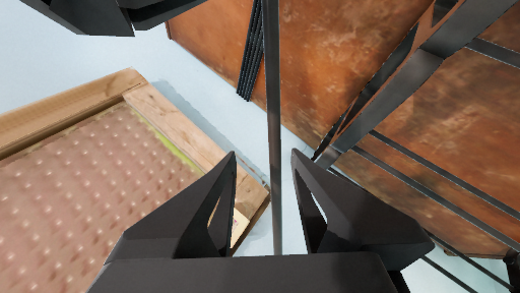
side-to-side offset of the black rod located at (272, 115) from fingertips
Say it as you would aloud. Right: seven millimetres.
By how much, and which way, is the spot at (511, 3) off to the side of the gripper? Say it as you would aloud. Right: one hundred forty-four millimetres.
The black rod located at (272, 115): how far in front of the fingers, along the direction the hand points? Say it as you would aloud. Thirteen millimetres.
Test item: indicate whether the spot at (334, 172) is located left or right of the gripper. Right.
